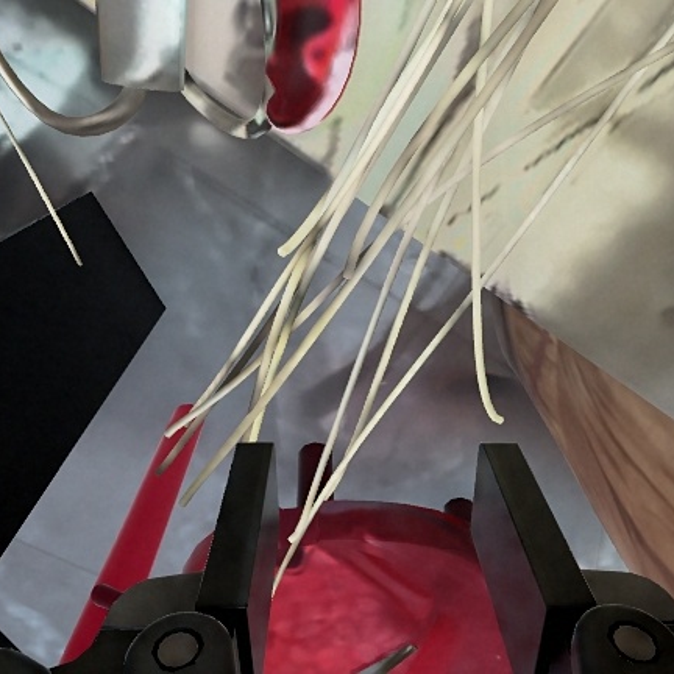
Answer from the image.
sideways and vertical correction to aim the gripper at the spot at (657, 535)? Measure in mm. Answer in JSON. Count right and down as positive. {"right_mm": 157, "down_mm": 148}
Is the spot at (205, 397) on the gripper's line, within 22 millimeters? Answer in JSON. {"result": false}
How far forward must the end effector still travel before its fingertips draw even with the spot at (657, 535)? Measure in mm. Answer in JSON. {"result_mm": 142}
